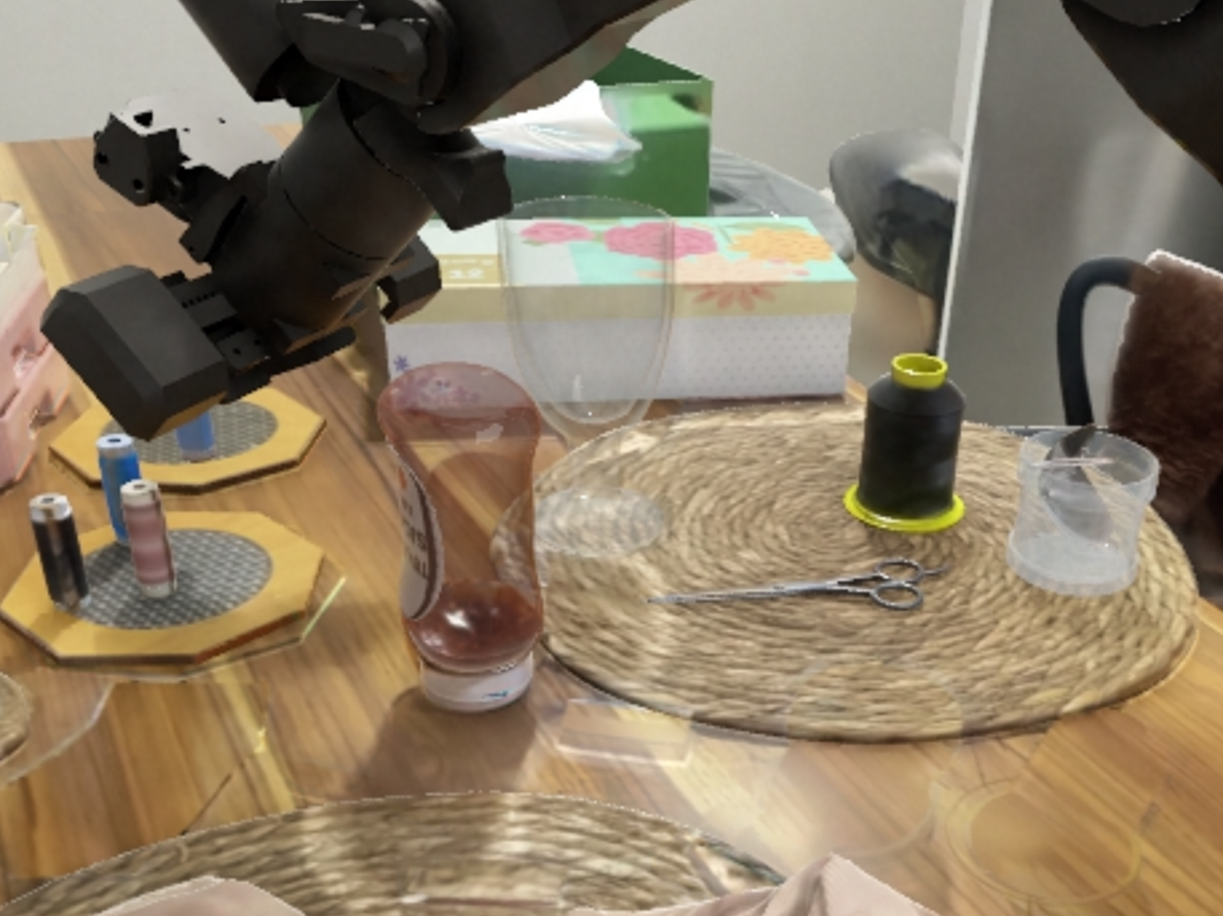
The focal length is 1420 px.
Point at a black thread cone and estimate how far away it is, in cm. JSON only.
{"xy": [913, 387], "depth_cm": 72.7}
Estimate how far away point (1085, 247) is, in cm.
210.0
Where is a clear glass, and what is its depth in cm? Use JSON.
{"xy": [616, 301], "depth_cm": 64.4}
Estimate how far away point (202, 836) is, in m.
0.517
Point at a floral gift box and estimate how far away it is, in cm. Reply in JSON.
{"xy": [772, 341], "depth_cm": 89.4}
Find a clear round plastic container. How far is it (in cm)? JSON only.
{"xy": [1077, 520], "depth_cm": 68.3}
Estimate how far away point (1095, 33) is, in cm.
37.6
